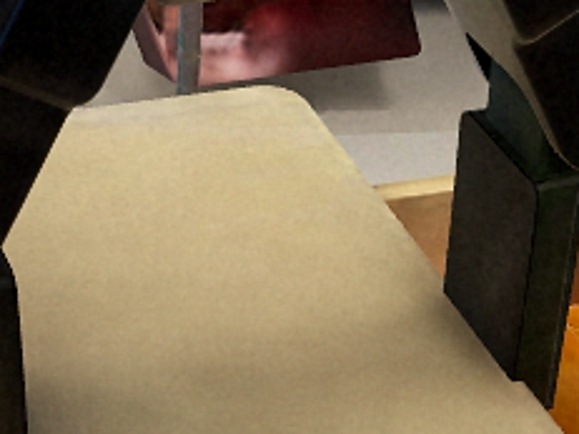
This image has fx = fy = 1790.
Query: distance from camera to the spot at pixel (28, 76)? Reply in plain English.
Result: The estimated depth of the spot at pixel (28, 76) from the camera is 17.7 cm.
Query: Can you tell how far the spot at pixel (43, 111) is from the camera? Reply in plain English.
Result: In camera coordinates, the spot at pixel (43, 111) has a depth of 18.4 cm.
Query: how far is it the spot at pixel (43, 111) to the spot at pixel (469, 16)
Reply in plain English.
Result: The spot at pixel (43, 111) and the spot at pixel (469, 16) sit about 5.8 cm from each other.
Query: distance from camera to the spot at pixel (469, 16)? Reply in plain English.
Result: Looking through the camera, the spot at pixel (469, 16) is about 21.5 cm away.
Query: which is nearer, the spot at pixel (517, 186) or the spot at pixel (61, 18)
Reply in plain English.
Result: Between the spot at pixel (517, 186) and the spot at pixel (61, 18), the lens is nearest to the spot at pixel (61, 18).
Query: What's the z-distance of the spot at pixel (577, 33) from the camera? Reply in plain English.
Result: The distance from the camera to the spot at pixel (577, 33) is 20.4 cm.
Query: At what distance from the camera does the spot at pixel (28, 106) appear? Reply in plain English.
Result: The spot at pixel (28, 106) is at a depth of 18.3 cm.
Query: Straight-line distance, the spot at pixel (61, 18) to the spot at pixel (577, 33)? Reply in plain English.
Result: The spot at pixel (61, 18) and the spot at pixel (577, 33) sit about 6.2 cm from each other.
